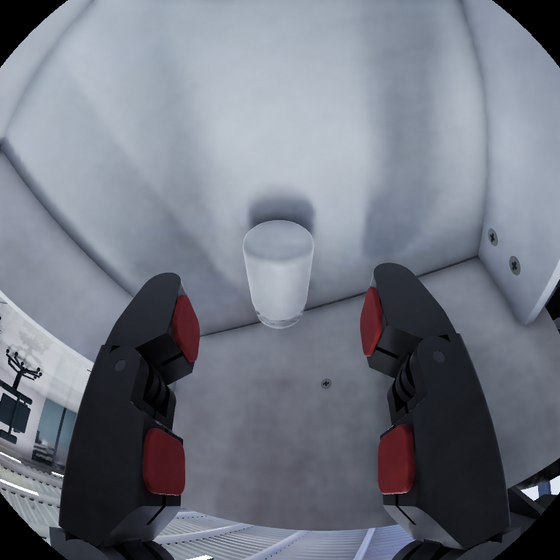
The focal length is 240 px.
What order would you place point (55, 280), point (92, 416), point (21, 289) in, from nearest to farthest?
point (92, 416)
point (21, 289)
point (55, 280)

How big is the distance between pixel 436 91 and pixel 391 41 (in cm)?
3.7

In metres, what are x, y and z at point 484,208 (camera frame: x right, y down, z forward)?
(0.156, -0.055, 0.132)

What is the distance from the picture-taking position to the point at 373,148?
0.11m

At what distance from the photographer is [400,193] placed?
0.13 metres

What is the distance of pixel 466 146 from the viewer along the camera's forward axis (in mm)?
103

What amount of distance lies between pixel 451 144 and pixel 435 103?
1.13 inches

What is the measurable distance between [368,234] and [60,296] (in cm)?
23.8

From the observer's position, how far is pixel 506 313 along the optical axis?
0.13 meters

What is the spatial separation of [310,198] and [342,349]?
11.4cm

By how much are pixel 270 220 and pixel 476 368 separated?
0.17 meters

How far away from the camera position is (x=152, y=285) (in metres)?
0.12

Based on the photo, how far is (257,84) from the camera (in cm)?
9.1

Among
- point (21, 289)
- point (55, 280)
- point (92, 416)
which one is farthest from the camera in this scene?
point (55, 280)

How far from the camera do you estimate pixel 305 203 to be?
0.14 m

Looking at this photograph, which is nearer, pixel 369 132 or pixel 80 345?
pixel 369 132

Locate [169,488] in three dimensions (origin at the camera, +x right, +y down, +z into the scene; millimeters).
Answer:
(-43, 80, 62)

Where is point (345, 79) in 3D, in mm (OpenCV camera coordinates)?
(32, -98, 87)

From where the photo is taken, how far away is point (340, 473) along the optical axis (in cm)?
11.7

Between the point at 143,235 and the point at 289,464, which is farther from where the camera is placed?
the point at 143,235

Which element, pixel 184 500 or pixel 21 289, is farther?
pixel 184 500

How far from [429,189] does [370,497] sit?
19.8 cm

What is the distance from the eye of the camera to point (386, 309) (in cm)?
10.4
